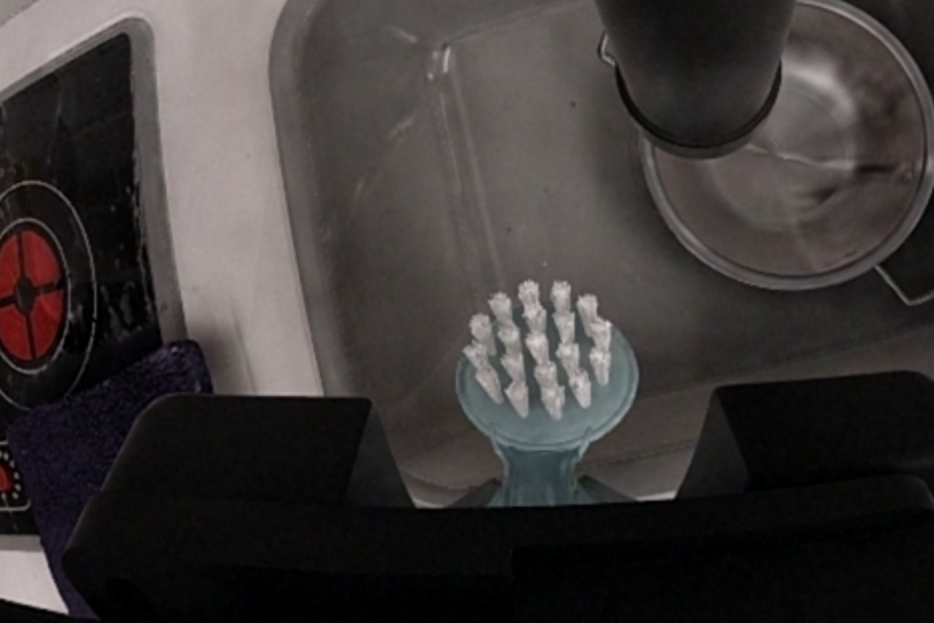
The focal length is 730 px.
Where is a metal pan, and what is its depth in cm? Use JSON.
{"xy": [796, 199], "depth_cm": 24.4}
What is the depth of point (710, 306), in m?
0.249
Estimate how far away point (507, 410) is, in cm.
15.7
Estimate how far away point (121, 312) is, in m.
0.225
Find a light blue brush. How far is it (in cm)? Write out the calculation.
Position in the image: (513, 374)
Opposite edges: (474, 424), (634, 354)
Apparent size = sqrt((634 - 474)**2 + (424 - 354)**2) = 175 px
Real size ~ 3.9 cm
Depth = focal length * real size / apparent size = 730 * 3.9 / 175 = 16.3 cm
